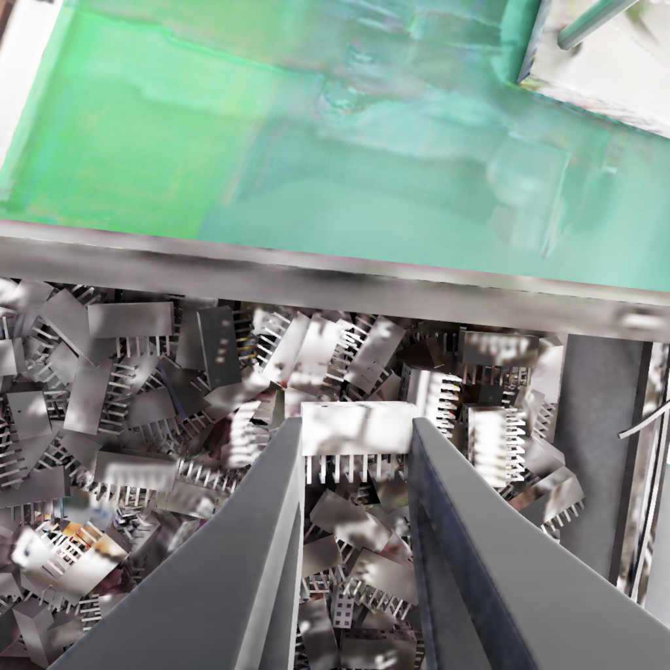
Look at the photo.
| the loose connector seen at 392,426 distance from lens (inches) | 3.9 |
| point 500,339 depth (from camera) (inches) | 5.9 |
| line length the loose connector seen at 392,426 to point 604,317 (inches) | 1.5 |
| sensor-to-point 13,449 distance (inches) | 5.9 |
